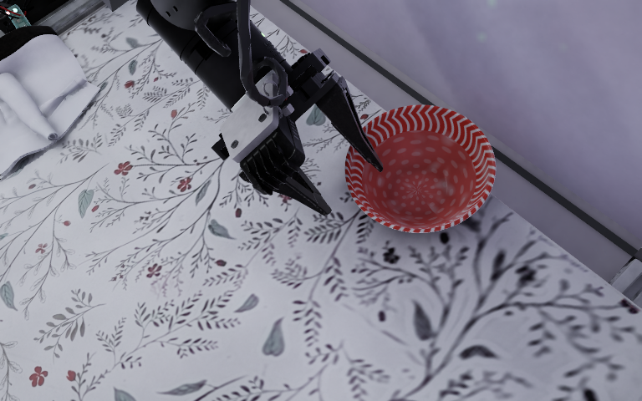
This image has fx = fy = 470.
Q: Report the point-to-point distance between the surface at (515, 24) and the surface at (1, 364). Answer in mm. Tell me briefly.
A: 521 mm or so.
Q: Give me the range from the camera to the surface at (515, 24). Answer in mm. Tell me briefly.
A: Around 364 mm.
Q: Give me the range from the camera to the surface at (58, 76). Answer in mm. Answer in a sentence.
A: The camera is 575 mm from the surface at (58, 76).
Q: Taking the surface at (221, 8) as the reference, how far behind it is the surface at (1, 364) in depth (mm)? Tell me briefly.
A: 155 mm farther.
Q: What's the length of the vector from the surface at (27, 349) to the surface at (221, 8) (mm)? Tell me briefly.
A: 355 mm or so.
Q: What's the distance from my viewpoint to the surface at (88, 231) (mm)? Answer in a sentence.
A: The depth is 468 mm.
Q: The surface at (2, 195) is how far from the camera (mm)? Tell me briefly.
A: Maybe 508 mm.
